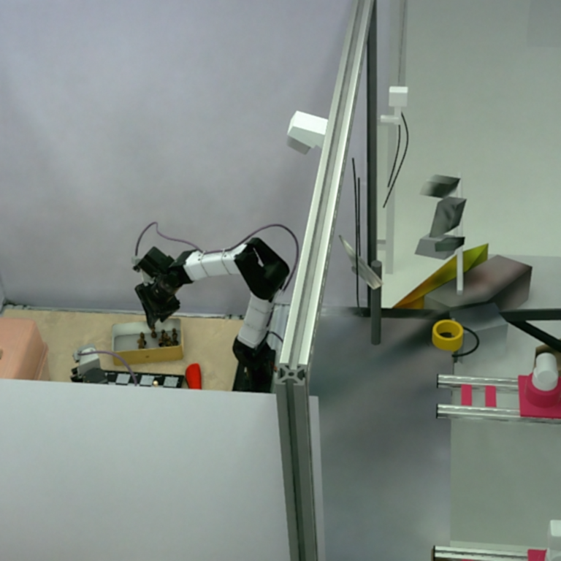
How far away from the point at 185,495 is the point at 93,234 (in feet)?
4.583

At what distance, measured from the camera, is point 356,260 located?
103.97 inches

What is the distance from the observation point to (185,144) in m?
2.784

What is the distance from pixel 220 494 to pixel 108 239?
55.63 inches

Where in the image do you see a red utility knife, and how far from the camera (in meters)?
[190,376], 2.884 meters

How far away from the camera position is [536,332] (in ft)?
8.619

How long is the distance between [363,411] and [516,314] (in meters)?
0.462

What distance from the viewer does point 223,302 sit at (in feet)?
10.257

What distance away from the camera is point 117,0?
254.2 cm

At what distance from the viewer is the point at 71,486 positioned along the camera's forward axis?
1.773 meters

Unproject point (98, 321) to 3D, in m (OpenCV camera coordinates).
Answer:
(-0.512, 0.114, 3.087)

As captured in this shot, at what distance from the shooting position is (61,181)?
2907 millimetres

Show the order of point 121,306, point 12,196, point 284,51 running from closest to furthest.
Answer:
point 284,51 → point 12,196 → point 121,306

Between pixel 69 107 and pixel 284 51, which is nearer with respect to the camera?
pixel 284 51

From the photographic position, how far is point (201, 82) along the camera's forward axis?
2.661 m

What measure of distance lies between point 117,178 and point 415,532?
1179 millimetres

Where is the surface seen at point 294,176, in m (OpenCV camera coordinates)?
(0.036, -0.266, 2.811)

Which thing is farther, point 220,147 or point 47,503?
point 220,147
